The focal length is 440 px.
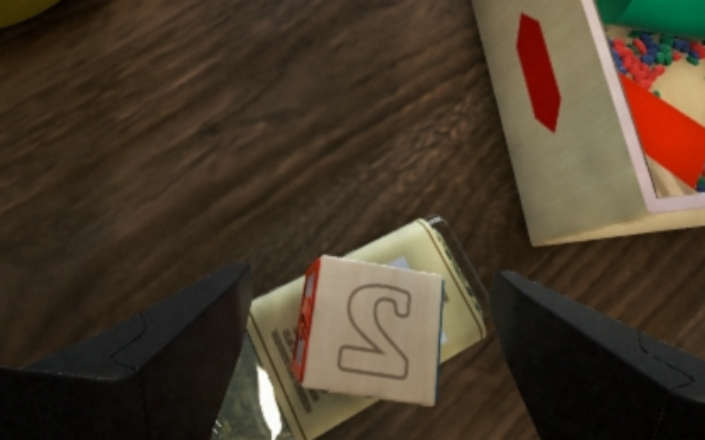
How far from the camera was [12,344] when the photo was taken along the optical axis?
0.492 ft

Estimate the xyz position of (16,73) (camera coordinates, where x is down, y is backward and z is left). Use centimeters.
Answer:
(-6.1, -16.9, 14.0)

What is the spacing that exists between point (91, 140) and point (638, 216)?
0.198m

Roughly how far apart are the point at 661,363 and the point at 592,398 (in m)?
0.012

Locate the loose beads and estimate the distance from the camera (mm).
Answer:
[692, 49], 225 mm

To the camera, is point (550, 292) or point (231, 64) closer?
point (550, 292)

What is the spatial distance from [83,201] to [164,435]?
0.428 feet

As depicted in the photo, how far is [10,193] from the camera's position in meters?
0.160

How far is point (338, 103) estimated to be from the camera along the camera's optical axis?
192mm

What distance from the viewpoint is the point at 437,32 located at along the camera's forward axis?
0.210 meters

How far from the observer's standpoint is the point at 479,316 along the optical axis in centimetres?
13.8

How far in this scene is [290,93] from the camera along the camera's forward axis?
0.189m

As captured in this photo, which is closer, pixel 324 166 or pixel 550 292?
pixel 550 292

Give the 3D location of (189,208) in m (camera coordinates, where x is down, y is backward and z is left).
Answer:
(-0.005, -0.171, 0.066)

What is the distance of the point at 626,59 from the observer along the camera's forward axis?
0.214 m

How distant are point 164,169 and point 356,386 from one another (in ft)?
0.400

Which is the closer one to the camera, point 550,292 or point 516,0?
point 550,292

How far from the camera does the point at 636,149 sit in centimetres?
13.9
